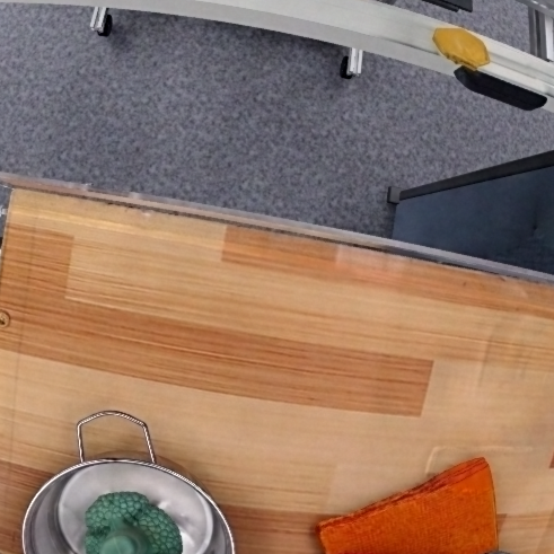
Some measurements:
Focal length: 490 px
Give me the range from the camera to the green toy at x=155, y=537. (in cm) No need to be exact. The range from the camera to the green toy at x=155, y=537 is 20 centimetres.
How far from the camera would you say the orange cloth at x=433, y=534 is, in cm? No need to be exact. The orange cloth at x=433, y=534 is at a depth of 24 centimetres.
Q: distance between the orange cloth at x=433, y=534 and the green toy at x=155, y=537, in cm? No need to be exact. A string stretched from the orange cloth at x=433, y=534 to the green toy at x=155, y=537 would measure 15 centimetres.
What distance is the surface at x=94, y=302 from the camera at, in cm? No need to be exact. The surface at x=94, y=302 is at a depth of 21 centimetres.
Compared with the surface at x=129, y=165, is the surface at x=88, y=367 farther from the camera? Reply YES or NO. NO.
Does the surface at x=207, y=63 appear closer to the camera than the surface at x=367, y=255 in this picture? Reply YES or NO. NO.
Please compute the straight-line distance between the surface at x=152, y=357 and the surface at x=88, y=367. (in cm) No need to be exact. The estimated distance from the surface at x=88, y=367 to the surface at x=152, y=357 is 3 centimetres.
